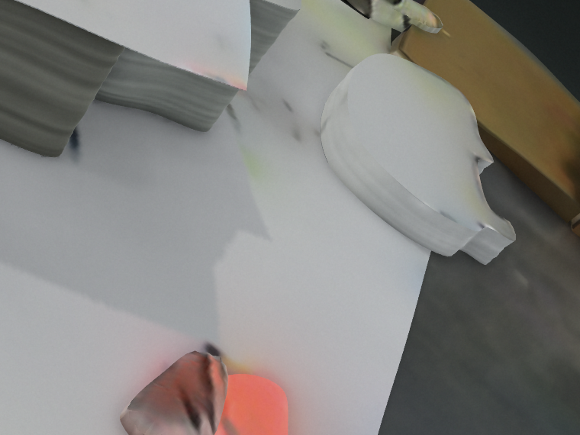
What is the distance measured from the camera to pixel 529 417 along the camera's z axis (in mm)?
914

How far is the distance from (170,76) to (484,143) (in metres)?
0.527

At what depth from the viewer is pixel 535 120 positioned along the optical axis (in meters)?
1.330

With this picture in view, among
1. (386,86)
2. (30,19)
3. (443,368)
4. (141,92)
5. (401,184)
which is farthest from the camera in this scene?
(386,86)

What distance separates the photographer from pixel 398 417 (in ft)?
2.597

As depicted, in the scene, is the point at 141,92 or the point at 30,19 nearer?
the point at 30,19

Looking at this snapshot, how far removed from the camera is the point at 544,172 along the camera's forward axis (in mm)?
1233

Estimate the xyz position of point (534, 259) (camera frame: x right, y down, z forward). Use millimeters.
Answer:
(247, 43, 1124)

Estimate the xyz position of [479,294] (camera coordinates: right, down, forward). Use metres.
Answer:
(0.170, 0.069, 0.996)

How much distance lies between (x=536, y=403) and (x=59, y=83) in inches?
19.67

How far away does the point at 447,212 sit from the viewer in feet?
3.176

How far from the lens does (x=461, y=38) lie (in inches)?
53.38

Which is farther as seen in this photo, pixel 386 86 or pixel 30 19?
pixel 386 86

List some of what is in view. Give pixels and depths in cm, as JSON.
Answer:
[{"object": "white rounded slab", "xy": [401, 153], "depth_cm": 98.3}, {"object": "flat coral-red slab", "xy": [239, 433], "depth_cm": 65.9}]

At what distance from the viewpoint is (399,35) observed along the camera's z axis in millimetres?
1264

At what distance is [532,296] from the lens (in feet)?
3.495

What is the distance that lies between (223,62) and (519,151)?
24.30 inches

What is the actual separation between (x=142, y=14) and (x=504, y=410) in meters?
0.446
